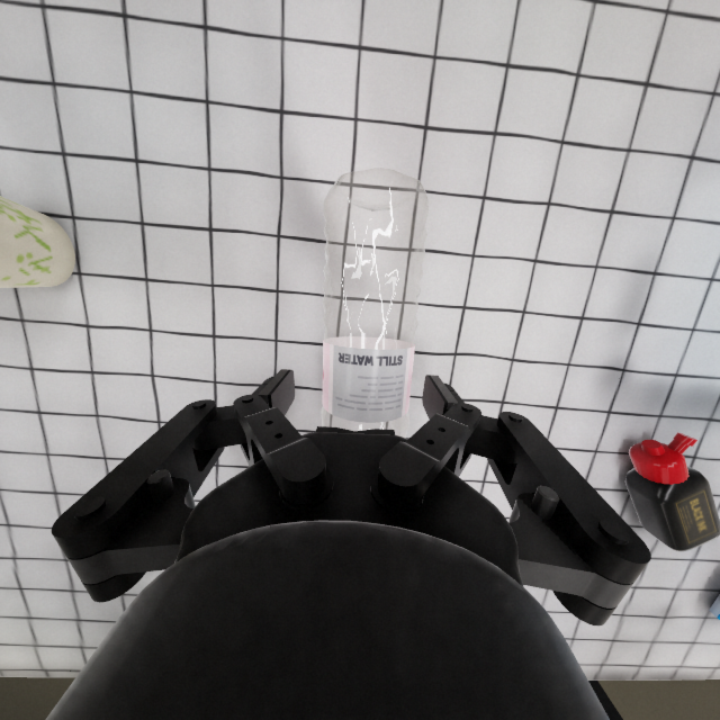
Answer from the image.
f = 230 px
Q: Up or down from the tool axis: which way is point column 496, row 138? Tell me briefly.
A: It's up.
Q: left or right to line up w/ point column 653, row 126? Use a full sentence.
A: To reach point column 653, row 126, the hand has to go right.
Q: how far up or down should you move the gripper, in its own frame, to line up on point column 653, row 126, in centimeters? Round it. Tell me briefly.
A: Shift 16 centimeters up.
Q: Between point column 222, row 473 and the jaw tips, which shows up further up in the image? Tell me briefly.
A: The jaw tips are further up in the image.
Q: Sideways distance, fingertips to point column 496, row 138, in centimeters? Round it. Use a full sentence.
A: The left/right gap between the gripper fingers and point column 496, row 138 measures 9 centimeters to the right.
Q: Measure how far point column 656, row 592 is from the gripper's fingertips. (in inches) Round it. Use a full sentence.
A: Measured from the fingertips, point column 656, row 592 is 16 inches away.
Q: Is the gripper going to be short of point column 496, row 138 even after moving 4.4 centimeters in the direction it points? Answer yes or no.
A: Yes
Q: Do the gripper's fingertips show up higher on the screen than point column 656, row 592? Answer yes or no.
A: Yes.
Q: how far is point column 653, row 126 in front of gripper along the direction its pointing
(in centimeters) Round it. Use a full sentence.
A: Measured along the approach axis, the fingertips are short of point column 653, row 126 by 6 centimeters.
